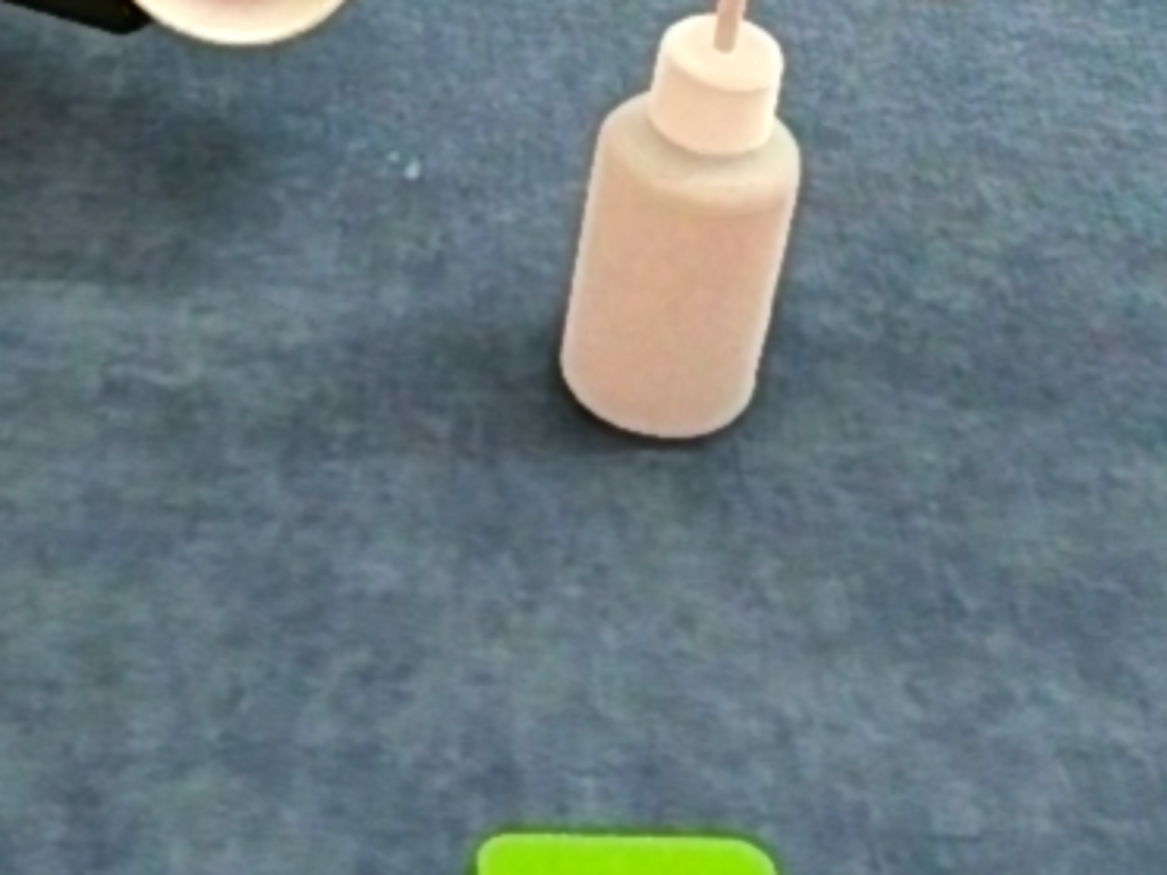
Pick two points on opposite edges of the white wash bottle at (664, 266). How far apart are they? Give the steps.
Physical span ≈ 5.2 cm
Opposite edges: (579, 249), (773, 288)
Apparent span = √((773 - 579)² + (288 - 249)²) = 198 px
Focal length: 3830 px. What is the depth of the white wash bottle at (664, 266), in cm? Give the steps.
Depth = focal length × physical span / apparent span = 3830 × 5.2 / 198 = 100.6 cm
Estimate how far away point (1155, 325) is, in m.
1.092
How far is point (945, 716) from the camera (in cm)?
94.2
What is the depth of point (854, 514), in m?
1.000
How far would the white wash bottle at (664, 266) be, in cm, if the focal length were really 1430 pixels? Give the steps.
Depth = focal length × physical span / apparent span = 1430 × 5.2 / 198 = 37.6 cm
